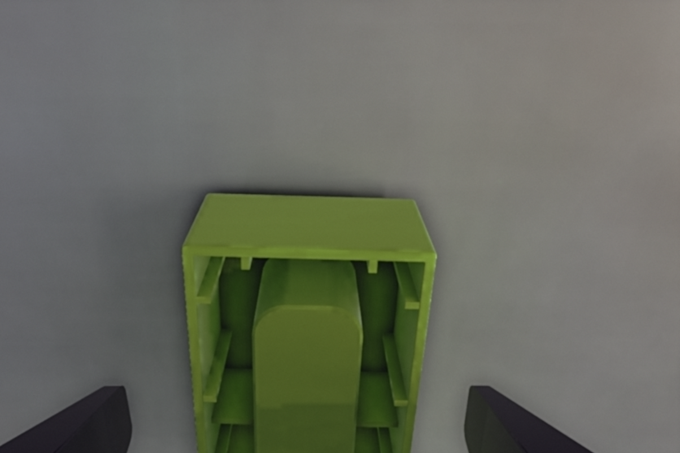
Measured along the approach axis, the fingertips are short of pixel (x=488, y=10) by 18 mm.
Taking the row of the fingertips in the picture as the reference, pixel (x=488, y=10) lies above it.
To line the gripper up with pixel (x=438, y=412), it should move 26 mm right and 16 mm down.
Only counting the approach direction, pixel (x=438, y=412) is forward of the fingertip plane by 18 mm.
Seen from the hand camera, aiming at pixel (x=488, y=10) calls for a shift up.
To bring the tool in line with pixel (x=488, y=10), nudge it right.
